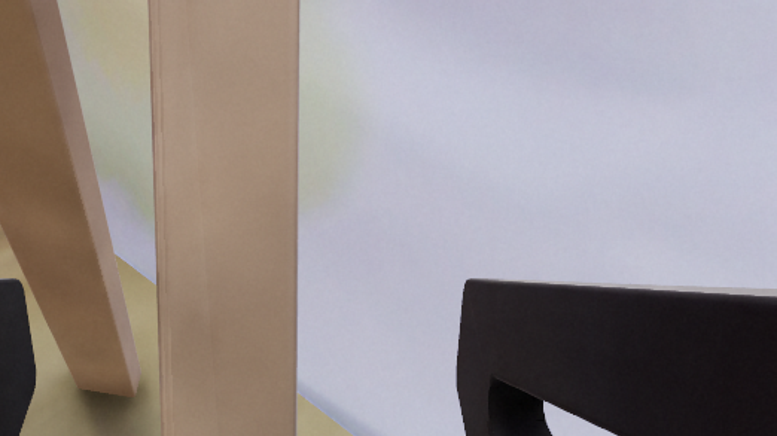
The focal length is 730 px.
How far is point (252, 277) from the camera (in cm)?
9.4
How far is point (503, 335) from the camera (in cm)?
7.0
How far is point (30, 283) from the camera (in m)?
0.195
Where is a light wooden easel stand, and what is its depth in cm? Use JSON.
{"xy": [246, 253], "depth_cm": 9.3}
